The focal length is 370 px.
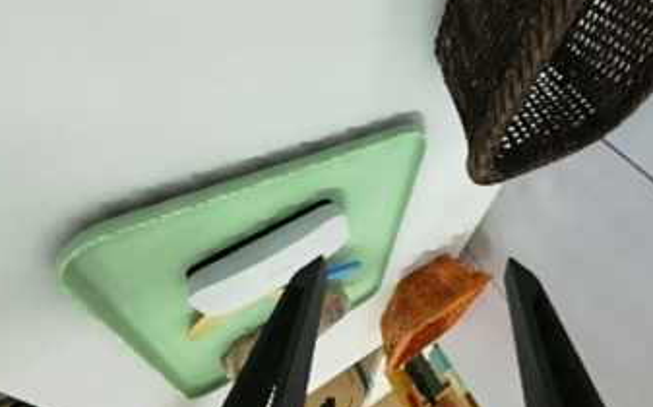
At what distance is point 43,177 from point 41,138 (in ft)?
0.082

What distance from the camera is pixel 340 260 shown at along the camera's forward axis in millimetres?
461

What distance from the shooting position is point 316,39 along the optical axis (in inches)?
8.14

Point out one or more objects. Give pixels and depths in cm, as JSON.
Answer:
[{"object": "white case", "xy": [233, 289], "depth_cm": 32.8}]

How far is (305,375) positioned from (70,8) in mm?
160

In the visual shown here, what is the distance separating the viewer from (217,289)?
320 mm

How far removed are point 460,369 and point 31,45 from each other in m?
1.056

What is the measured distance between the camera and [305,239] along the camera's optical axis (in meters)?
0.319

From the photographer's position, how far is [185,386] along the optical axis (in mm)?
515

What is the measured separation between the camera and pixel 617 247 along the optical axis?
1.361 ft

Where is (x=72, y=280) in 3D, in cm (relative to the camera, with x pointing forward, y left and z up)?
(27.3, 13.8, -3.7)

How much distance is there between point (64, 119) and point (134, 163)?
4.2 cm

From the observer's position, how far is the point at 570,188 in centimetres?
44.5

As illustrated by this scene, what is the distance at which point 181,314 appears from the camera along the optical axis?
382mm

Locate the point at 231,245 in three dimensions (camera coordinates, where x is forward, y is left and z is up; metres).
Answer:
(0.329, 0.064, -0.025)
